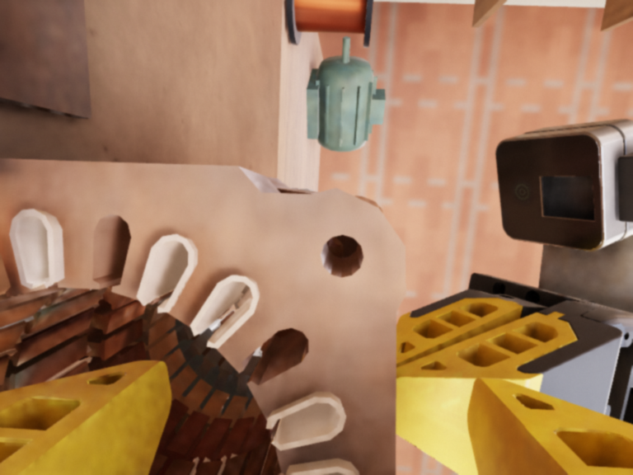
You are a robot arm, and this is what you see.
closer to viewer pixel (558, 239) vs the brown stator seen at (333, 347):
The brown stator seen at (333, 347)
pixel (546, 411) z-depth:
7.3 cm
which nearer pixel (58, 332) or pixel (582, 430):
Pixel (582, 430)
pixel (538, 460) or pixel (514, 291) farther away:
Pixel (514, 291)
